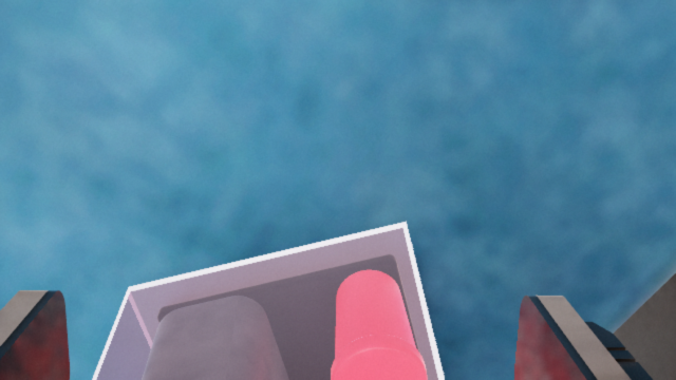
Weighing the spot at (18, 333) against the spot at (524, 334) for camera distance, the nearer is the spot at (18, 333).
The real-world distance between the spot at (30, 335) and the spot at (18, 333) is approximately 0.4 cm.
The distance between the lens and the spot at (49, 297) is 13.5 cm.
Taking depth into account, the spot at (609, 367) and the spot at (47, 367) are 9.3 cm apart.
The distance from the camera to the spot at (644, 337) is 39.6 cm.
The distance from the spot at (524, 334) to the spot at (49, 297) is 8.6 cm.
